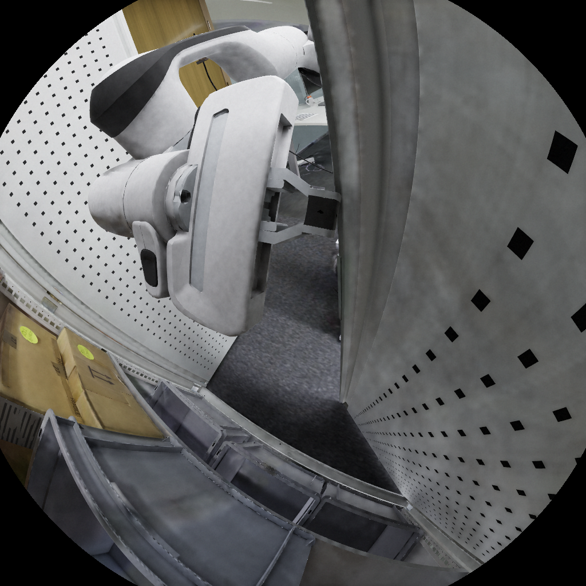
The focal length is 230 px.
Relative to the camera, the spot at pixel (262, 248) is deeper than the spot at pixel (501, 352) by 10cm.
Between the spot at pixel (436, 420) and the spot at pixel (452, 419), the one closer to the camera is the spot at pixel (452, 419).
Given the spot at pixel (286, 117) and the spot at pixel (375, 375), the farther one from the lens is the spot at pixel (375, 375).
The spot at pixel (418, 377) and the spot at pixel (436, 420) sit about 6cm from each other.
The 3D distance between the spot at pixel (452, 419) and the spot at pixel (501, 352) comes to 11cm.
The range from the camera to the spot at pixel (418, 377) is 18cm.
A straight line from the spot at pixel (286, 117) to the spot at pixel (375, 375) would be 32cm long.
